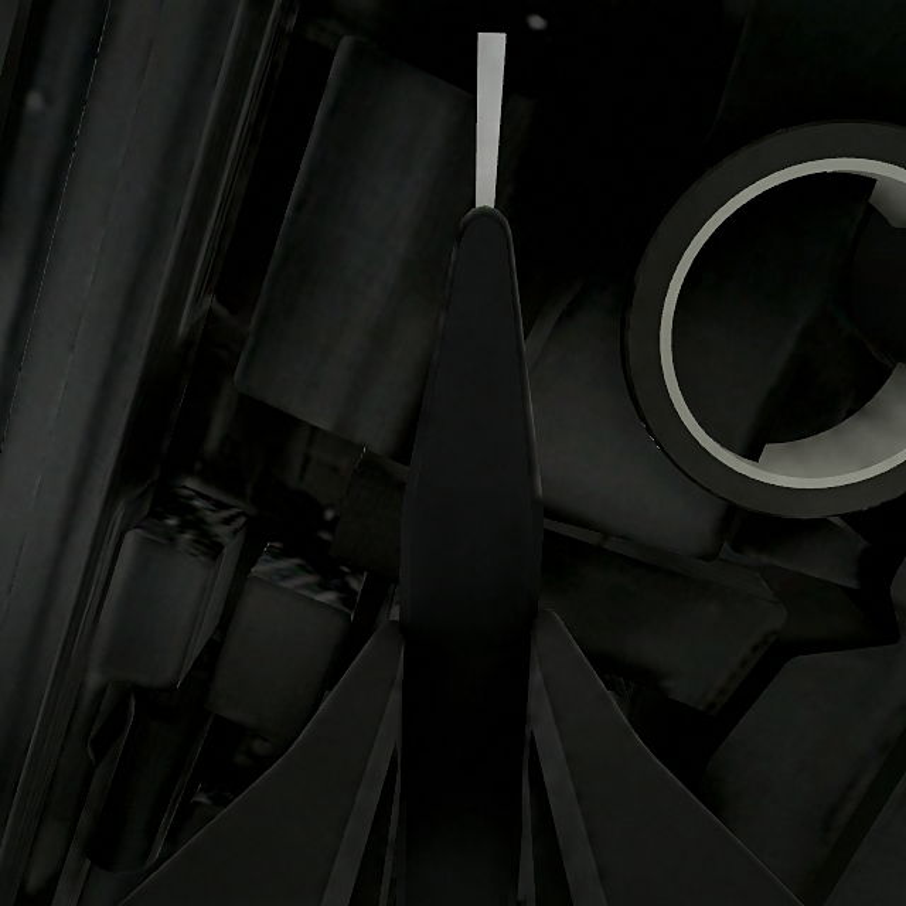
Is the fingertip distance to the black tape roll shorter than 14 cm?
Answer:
yes
